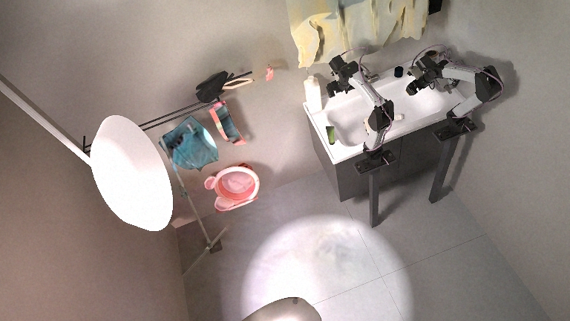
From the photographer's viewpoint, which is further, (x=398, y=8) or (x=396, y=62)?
(x=396, y=62)

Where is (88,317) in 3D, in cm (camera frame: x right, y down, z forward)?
(-79.4, 63.5, 140.0)

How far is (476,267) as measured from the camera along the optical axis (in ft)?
7.103

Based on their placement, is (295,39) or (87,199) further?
(87,199)

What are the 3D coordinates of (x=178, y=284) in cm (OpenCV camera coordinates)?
(-73.5, 85.8, 238.9)

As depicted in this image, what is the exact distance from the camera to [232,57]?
1744 mm

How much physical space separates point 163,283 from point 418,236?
1697 mm

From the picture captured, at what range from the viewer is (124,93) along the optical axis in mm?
1706

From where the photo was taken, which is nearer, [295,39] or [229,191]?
[295,39]

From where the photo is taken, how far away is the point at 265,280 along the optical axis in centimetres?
238.3

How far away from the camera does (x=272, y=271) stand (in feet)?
7.902

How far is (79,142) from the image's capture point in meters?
1.838

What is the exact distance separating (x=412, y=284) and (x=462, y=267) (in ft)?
1.093

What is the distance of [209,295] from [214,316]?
0.494 feet

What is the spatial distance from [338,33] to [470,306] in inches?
68.79

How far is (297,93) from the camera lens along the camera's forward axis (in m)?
2.070

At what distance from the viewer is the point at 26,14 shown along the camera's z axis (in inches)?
51.84
